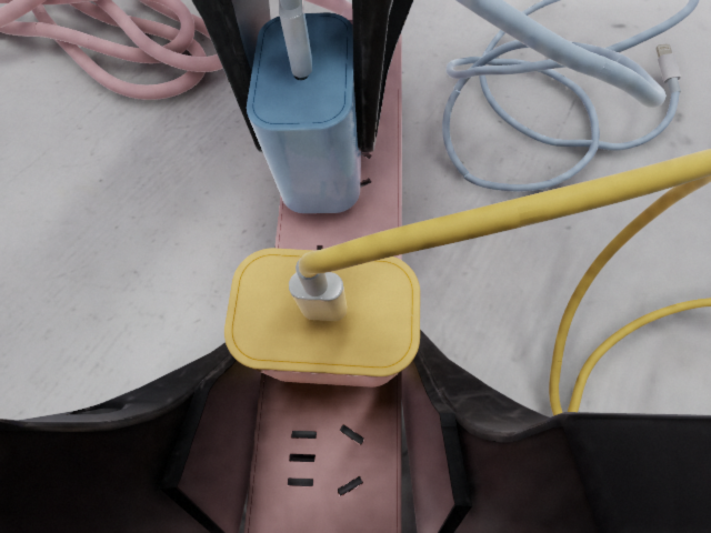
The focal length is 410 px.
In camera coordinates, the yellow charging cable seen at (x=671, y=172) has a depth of 4.7 centimetres.
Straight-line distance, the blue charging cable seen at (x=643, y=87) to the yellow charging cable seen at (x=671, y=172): 4.3 centimetres.
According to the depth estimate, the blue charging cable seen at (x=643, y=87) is 7.9 centimetres from the camera.
